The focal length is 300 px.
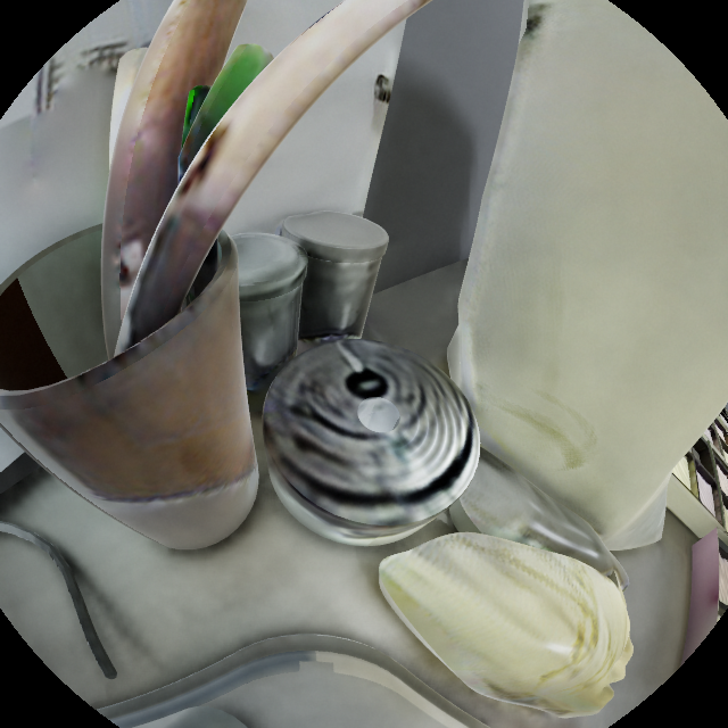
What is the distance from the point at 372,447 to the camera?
0.484ft

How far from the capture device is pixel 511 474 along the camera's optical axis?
0.168m

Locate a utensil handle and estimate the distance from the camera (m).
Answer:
(292,97), 0.037 m

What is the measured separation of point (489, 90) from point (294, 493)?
1.658 ft

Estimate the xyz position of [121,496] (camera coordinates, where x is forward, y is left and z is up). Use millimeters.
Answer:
(63, 73, -40)

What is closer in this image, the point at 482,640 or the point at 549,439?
the point at 482,640

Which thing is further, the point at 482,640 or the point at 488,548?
the point at 488,548

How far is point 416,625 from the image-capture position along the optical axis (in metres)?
0.098

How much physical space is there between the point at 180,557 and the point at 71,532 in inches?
3.23

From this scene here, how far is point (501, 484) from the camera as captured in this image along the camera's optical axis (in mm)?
160

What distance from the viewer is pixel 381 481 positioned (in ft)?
0.443

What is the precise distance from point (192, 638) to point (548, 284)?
10.06 inches

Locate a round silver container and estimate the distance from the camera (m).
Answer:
(394,461), 0.144 m

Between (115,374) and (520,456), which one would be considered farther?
(520,456)

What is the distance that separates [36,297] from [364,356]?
0.183 metres

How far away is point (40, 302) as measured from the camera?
0.069 meters

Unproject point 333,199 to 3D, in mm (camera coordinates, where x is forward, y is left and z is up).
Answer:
(214, 24, 130)

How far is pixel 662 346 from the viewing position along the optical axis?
3.61 inches

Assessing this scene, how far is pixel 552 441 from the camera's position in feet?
0.502
